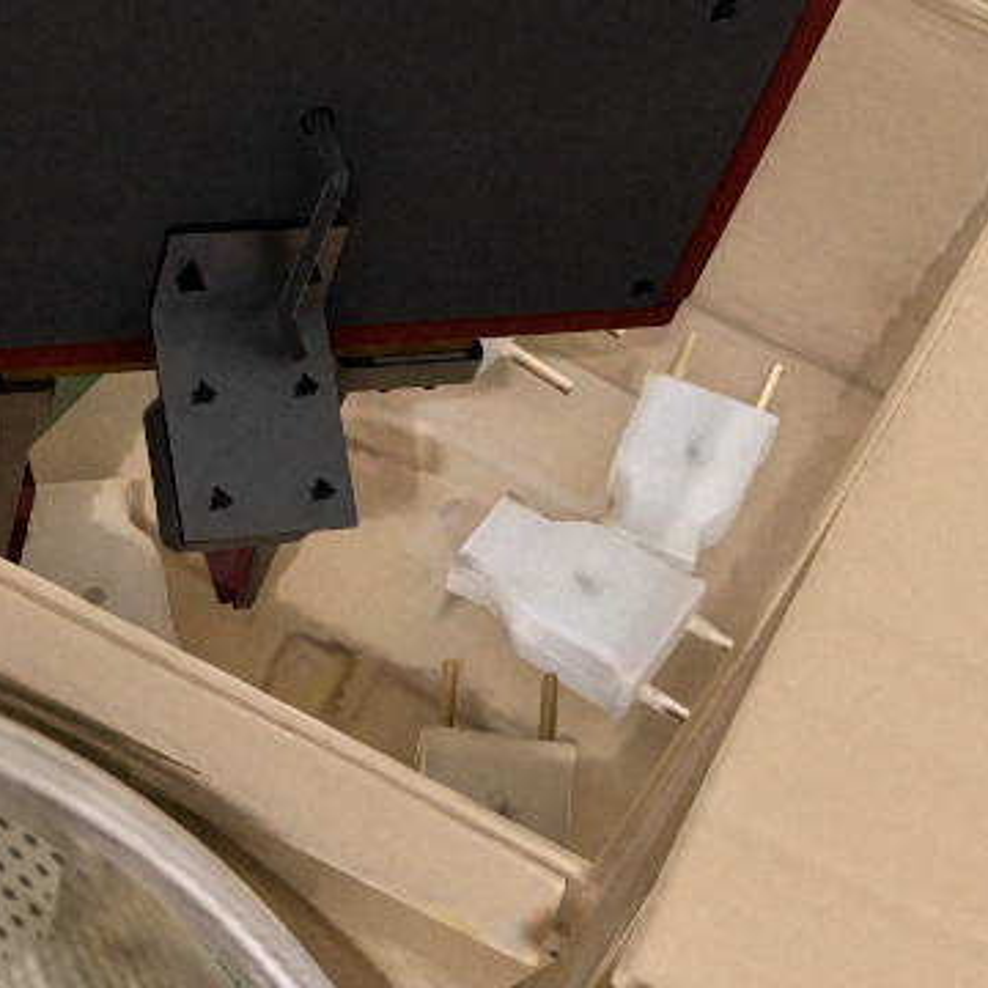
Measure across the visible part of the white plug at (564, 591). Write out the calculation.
True size ≈ 4.4 cm
Opposite edges: (472, 533), (666, 655)
Apparent size = √((666 - 472)² + (655 - 533)²) = 229 px
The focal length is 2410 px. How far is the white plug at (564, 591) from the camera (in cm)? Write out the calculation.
Depth = focal length · true size / apparent size = 2410 · 4.4 / 229 = 46.3 cm
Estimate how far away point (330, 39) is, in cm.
32.1
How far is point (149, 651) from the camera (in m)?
0.347
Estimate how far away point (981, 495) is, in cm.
37.1
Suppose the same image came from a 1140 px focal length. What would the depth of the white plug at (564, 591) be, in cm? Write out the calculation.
Depth = focal length · true size / apparent size = 1140 · 4.4 / 229 = 21.9 cm
